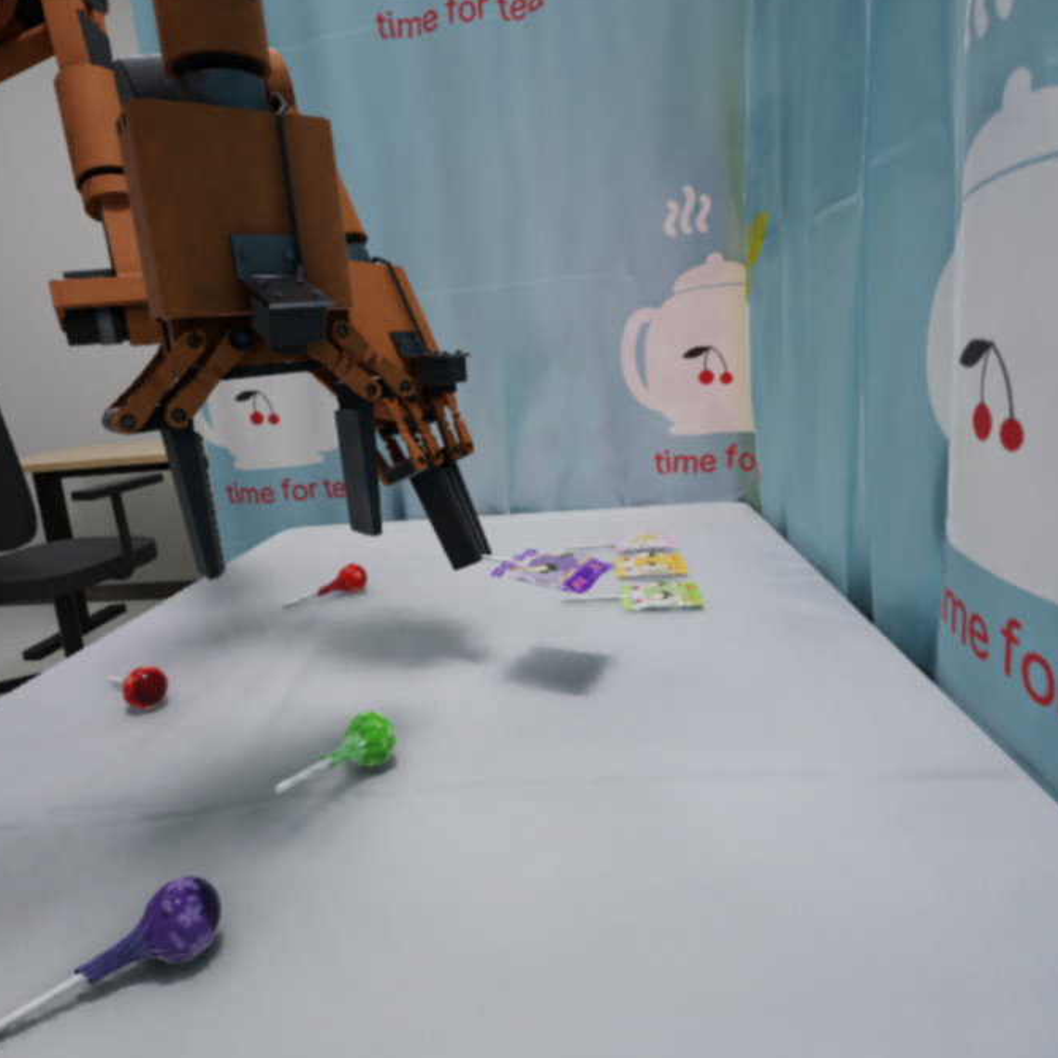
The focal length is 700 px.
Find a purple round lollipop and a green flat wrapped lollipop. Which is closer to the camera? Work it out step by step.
Purple round lollipop: pixel (181, 938), depth ≈ 24.0 cm
Green flat wrapped lollipop: pixel (654, 594), depth ≈ 54.3 cm
Depths: 24.0 < 54.3
Closer to the camera: purple round lollipop
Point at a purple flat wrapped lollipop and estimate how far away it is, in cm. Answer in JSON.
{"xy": [529, 567], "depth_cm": 42.9}
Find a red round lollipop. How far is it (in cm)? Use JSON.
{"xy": [148, 689], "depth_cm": 44.1}
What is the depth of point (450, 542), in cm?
45.5
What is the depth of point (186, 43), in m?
0.28
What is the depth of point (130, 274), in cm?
67.9
